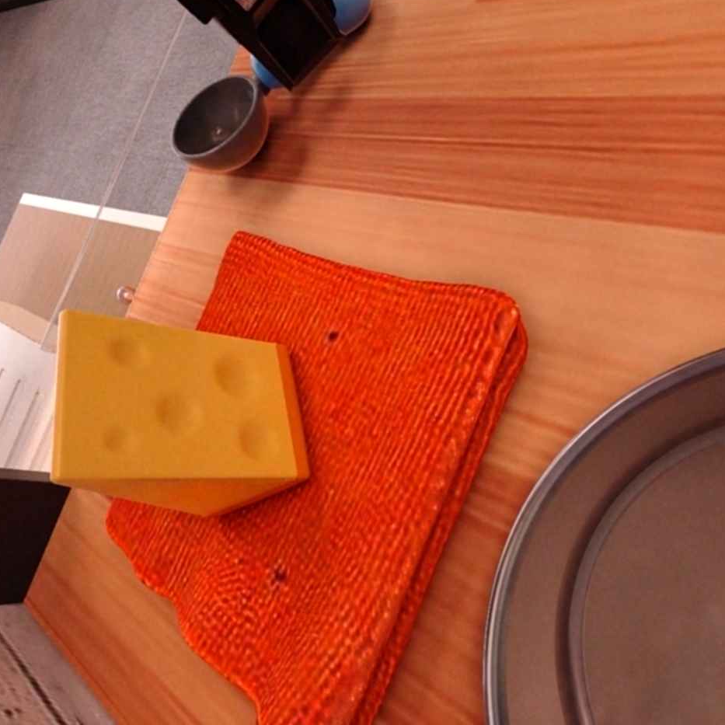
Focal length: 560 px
What's the minimum gripper opening that fits around the yellow cheese?
5.7 centimeters.
please estimate depth for the yellow cheese
12.2 centimeters.
